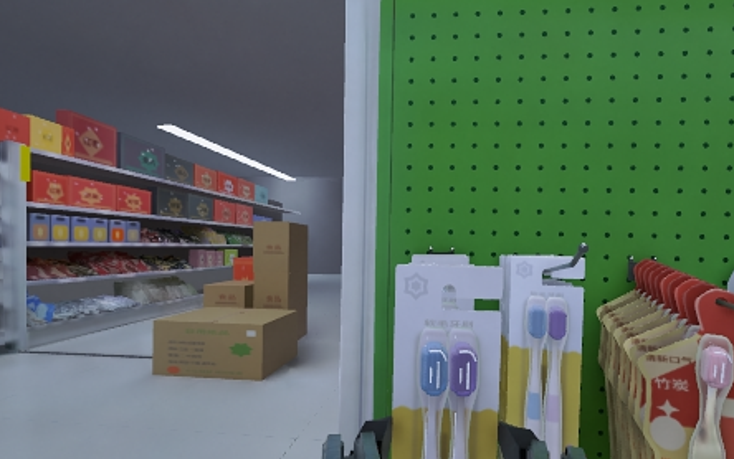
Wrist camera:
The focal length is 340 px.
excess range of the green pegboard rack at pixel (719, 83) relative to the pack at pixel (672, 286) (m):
0.069
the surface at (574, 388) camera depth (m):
0.260
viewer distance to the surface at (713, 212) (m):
0.308
